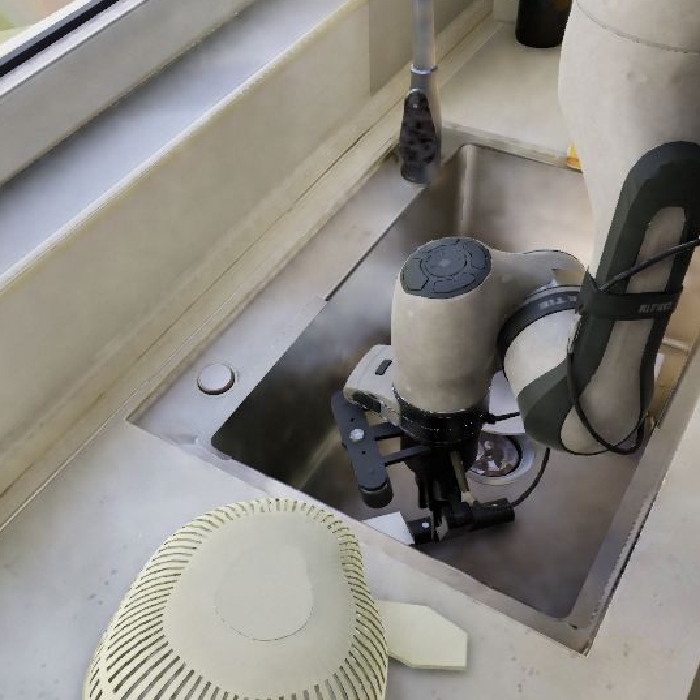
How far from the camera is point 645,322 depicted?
23.66 inches

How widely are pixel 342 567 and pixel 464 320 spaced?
212 millimetres

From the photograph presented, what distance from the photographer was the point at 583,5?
54.3cm

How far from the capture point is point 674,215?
1.824 ft

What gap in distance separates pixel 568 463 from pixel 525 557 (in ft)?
0.463

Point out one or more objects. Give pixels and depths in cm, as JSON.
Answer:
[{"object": "pale yellow colander", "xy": [287, 614], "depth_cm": 54.4}]

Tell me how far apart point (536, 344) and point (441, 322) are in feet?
0.246

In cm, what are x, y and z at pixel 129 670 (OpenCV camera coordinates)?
(-14.2, 20.8, 55.0)

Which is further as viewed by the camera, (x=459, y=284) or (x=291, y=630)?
(x=459, y=284)

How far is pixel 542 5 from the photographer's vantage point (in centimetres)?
120.5

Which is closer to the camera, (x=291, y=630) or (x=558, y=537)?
(x=291, y=630)

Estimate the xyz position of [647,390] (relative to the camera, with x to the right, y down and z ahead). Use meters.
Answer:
(0.218, 0.030, 0.641)

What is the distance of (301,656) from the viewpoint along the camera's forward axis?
52.8 cm

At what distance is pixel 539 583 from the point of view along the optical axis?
0.916 meters

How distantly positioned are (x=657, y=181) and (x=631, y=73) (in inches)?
2.62

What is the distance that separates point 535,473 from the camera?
1.013 m

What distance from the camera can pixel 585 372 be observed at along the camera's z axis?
618 mm

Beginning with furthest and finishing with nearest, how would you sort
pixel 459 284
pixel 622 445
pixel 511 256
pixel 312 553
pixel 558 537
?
pixel 622 445 → pixel 558 537 → pixel 511 256 → pixel 459 284 → pixel 312 553
